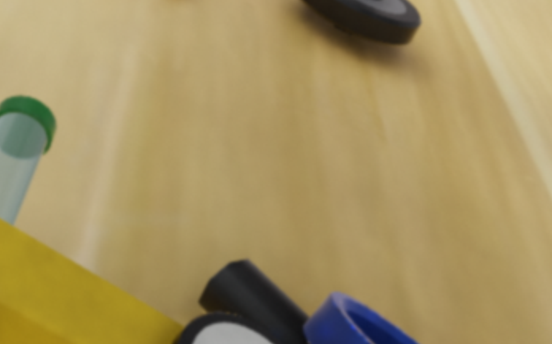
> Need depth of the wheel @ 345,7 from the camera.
41 centimeters.
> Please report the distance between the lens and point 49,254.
16 centimeters.
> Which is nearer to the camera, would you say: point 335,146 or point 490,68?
Point 335,146.
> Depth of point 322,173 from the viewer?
31 centimeters.
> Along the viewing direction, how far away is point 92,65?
31 centimeters.
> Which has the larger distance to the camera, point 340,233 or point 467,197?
Point 467,197.
